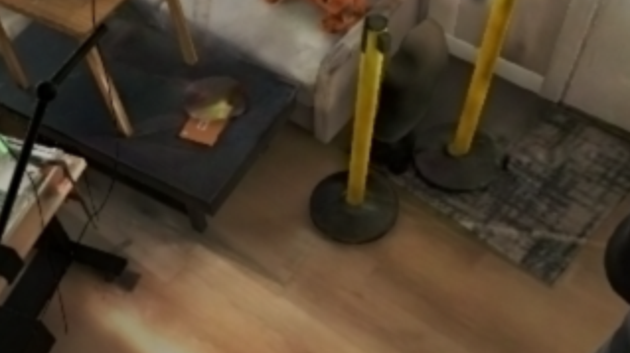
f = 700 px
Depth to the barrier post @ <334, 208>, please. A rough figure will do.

About 9 feet.

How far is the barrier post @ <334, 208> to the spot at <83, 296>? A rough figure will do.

I'd say 3 feet.

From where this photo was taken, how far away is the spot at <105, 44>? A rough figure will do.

Maybe 9 feet.

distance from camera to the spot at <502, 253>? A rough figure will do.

Roughly 9 feet.

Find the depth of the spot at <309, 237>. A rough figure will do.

Somewhere near 9 feet.

